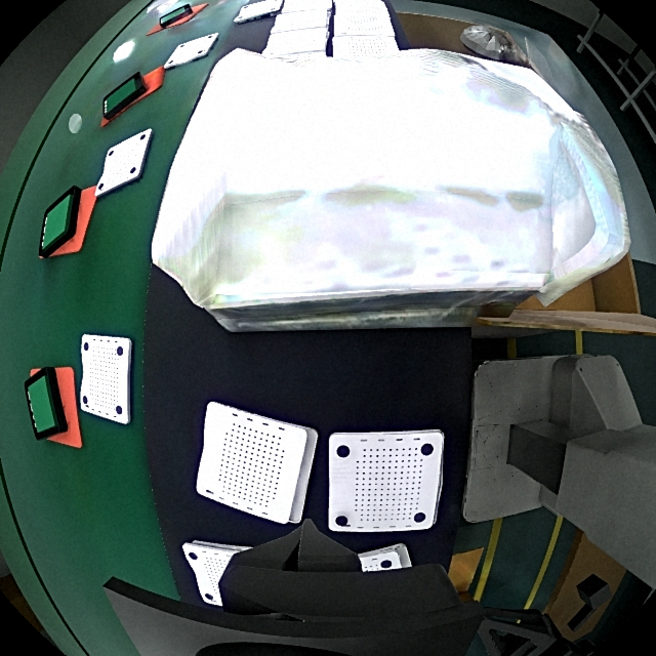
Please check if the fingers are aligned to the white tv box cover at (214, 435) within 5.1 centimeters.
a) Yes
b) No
b
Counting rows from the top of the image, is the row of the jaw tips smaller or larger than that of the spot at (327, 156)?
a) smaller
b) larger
b
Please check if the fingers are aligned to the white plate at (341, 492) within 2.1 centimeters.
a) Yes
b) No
b
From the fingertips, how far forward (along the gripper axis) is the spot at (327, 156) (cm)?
1.7 centimeters
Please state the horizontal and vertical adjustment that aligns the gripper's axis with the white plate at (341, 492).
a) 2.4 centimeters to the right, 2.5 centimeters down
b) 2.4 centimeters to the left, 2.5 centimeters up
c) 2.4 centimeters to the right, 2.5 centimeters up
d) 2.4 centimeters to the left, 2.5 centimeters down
a
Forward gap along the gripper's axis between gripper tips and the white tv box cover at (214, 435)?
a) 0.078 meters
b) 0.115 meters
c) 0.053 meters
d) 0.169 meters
b
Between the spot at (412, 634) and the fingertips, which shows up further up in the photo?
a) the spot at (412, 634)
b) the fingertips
b
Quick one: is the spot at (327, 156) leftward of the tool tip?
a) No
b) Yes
a
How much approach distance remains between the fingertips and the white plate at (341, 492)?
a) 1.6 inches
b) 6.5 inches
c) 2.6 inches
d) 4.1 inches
d
